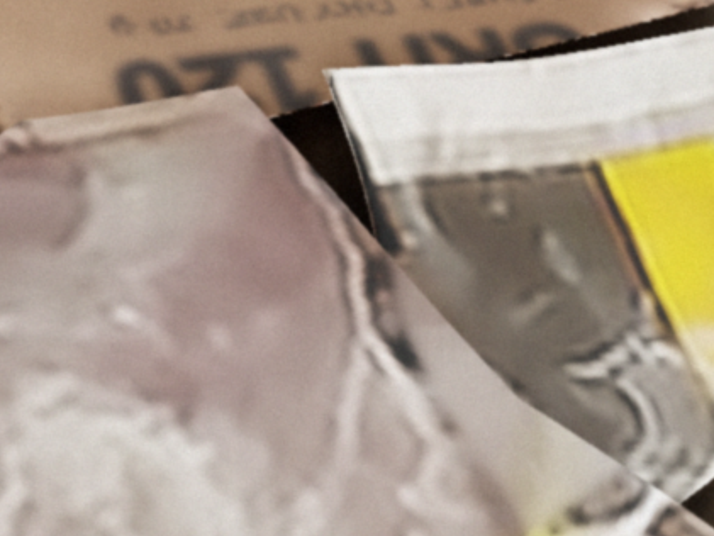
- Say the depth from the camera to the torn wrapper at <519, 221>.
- Somewhere near 21 centimetres.
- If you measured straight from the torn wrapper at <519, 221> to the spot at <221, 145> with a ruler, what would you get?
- I get 4 centimetres.
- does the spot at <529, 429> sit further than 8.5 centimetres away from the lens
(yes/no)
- Yes
